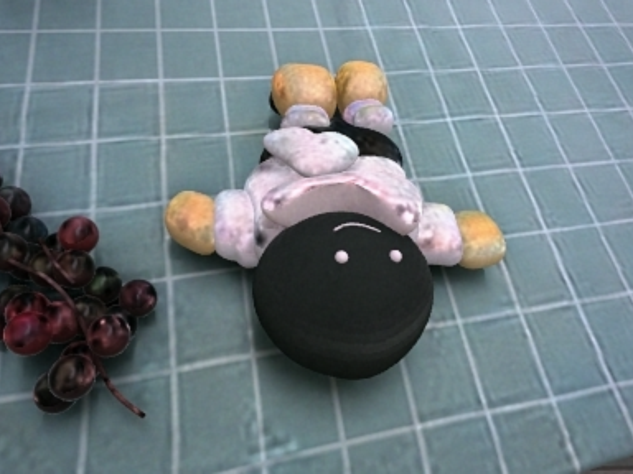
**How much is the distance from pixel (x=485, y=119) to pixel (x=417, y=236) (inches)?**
5.5 inches

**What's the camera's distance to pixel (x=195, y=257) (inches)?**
10.3 inches

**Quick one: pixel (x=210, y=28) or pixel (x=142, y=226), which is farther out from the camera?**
Pixel (x=210, y=28)

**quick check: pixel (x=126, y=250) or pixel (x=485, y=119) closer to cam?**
Pixel (x=126, y=250)

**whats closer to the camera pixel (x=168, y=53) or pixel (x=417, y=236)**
Pixel (x=417, y=236)

